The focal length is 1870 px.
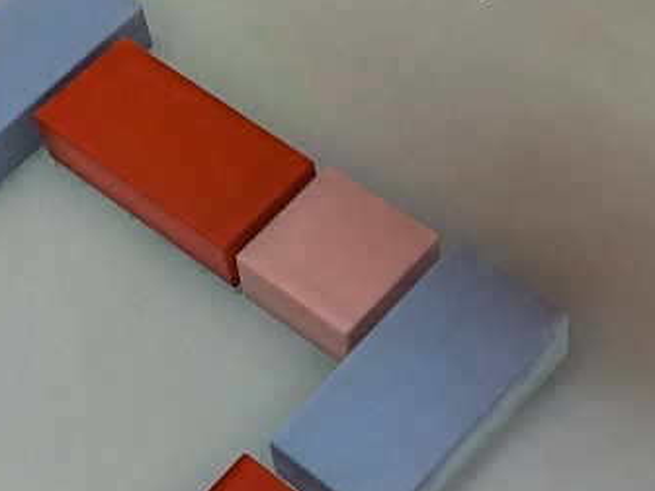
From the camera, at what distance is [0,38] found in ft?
1.36

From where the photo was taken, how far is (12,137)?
40.5cm

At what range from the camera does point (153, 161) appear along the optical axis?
39.0cm

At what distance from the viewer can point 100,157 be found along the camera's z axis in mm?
392

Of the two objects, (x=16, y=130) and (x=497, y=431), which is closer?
(x=497, y=431)

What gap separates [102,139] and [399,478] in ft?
0.33

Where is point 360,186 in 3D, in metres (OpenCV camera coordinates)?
(0.007, -0.012, 0.382)

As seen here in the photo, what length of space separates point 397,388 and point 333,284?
0.086ft

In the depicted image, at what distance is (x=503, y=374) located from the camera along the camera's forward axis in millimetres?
358

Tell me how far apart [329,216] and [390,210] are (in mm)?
12

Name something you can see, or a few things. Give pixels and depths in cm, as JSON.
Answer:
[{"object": "red block", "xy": [237, 178], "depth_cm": 38.6}]

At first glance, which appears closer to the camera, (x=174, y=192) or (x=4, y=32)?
(x=174, y=192)

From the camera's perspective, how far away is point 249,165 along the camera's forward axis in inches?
15.26

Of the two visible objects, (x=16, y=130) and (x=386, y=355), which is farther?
(x=16, y=130)

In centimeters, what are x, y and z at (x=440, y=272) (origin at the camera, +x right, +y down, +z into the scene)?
(2.3, 0.5, 37.1)

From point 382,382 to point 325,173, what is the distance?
50 mm

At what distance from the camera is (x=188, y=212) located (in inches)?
15.03

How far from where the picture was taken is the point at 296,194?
387 mm
